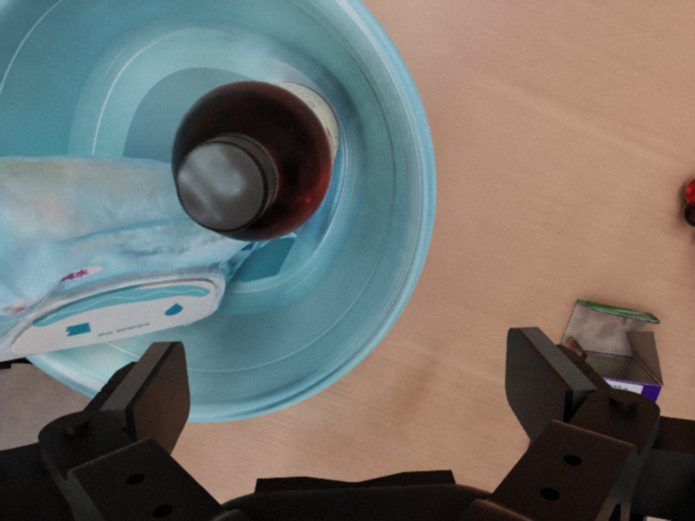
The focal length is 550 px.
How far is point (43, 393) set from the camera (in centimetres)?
38.6

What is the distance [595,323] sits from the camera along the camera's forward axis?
0.396 m

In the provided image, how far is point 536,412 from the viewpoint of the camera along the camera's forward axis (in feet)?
0.415

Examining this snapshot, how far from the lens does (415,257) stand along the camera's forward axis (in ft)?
0.928

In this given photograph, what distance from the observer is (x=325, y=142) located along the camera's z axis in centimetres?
22.0

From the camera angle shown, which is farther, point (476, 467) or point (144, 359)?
point (476, 467)

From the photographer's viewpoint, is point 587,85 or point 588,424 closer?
point 588,424

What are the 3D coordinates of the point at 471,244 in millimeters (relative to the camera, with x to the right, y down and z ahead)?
(86, -11, 381)

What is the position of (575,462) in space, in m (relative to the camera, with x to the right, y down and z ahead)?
(0.033, 0.029, 0.079)

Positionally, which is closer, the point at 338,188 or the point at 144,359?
the point at 144,359

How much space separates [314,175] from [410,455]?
29.9cm

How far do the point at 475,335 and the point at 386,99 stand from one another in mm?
205

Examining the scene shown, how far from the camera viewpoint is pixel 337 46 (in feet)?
0.933

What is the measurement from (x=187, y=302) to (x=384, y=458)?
0.219 m

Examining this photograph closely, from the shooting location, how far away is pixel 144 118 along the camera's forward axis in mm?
355

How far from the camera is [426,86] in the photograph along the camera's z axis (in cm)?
34.9

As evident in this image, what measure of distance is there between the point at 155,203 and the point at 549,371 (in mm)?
208
